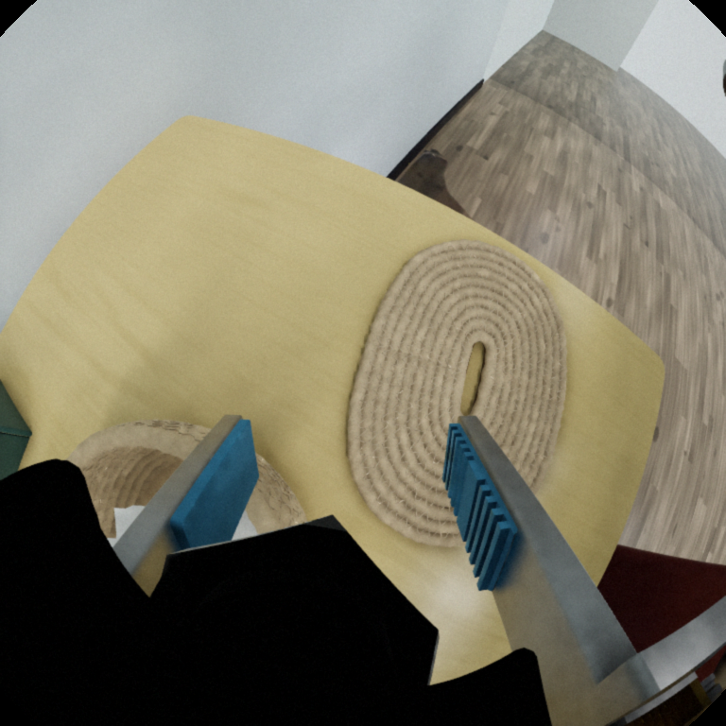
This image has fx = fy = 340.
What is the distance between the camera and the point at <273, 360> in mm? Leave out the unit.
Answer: 224
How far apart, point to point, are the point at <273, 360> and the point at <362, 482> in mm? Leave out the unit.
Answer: 100
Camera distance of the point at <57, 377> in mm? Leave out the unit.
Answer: 208
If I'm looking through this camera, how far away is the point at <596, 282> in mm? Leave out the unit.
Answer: 1155
